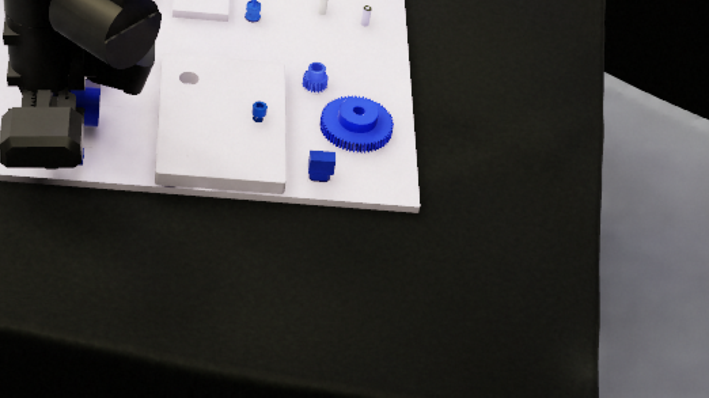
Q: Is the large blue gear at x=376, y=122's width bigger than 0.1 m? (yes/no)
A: no
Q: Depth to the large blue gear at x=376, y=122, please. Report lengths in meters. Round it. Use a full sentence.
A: The picture puts the large blue gear at x=376, y=122 at a depth of 1.8 m.
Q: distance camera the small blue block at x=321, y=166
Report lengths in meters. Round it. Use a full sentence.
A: The scene depth at the small blue block at x=321, y=166 is 1.7 m.
